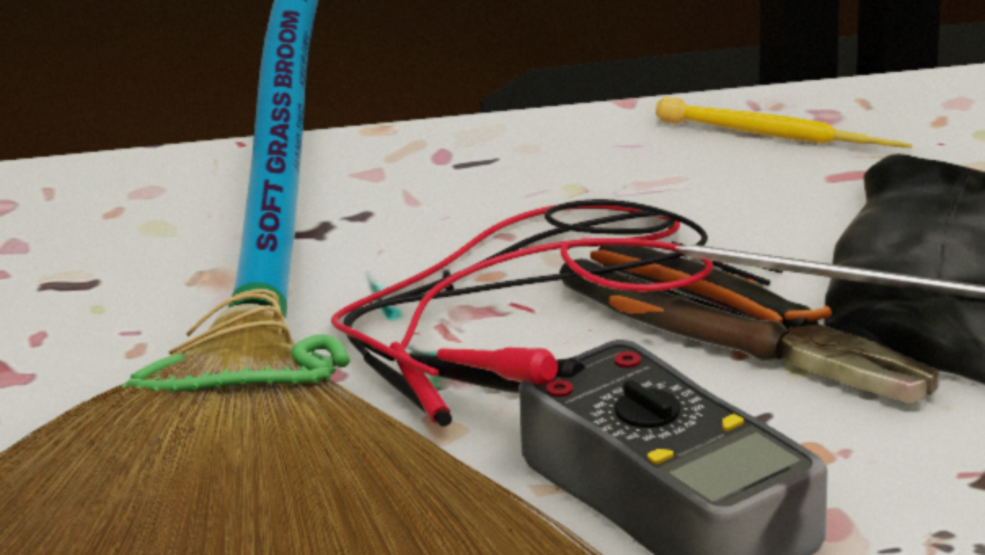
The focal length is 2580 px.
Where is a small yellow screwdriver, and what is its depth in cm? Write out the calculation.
Location: (811, 129)
Edge pixels: (655, 108), (911, 144)
Size in the image = sqrt((911 - 655)**2 + (144 - 108)**2) = 259 px
Physical size ~ 13.8 cm
Distance from the camera = focal length * physical size / size in the image = 2580 * 13.8 / 259 = 137.5 cm
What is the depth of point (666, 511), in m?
1.005
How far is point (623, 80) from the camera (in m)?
2.592
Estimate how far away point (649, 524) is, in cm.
101.8
